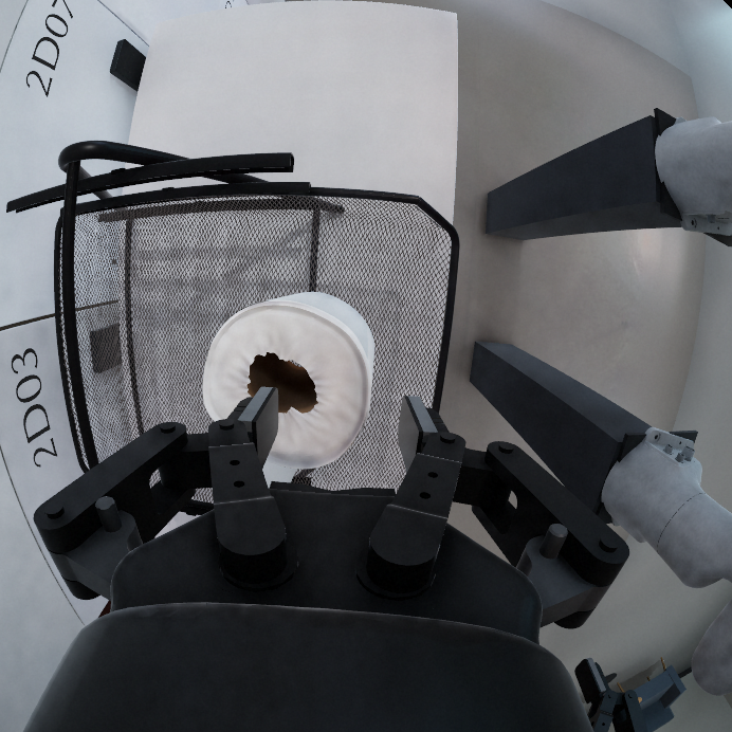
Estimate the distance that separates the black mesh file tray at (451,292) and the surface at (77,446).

About 379 mm.

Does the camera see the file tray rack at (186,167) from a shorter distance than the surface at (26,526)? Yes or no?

Yes.

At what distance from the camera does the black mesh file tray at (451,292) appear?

About 278 mm.

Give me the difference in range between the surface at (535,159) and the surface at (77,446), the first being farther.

About 746 mm.

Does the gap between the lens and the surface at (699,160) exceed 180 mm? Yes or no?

Yes.

